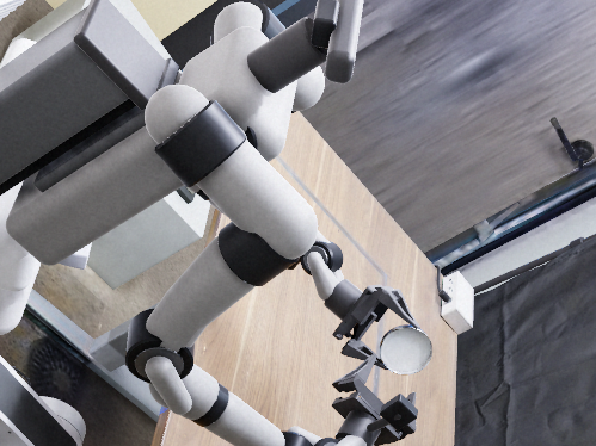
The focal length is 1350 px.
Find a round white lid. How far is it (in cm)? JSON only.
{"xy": [399, 348], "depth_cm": 217.7}
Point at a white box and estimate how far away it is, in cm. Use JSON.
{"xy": [461, 299], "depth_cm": 310.0}
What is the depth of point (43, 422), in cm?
256.2
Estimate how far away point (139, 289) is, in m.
3.67
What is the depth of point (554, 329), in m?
3.09
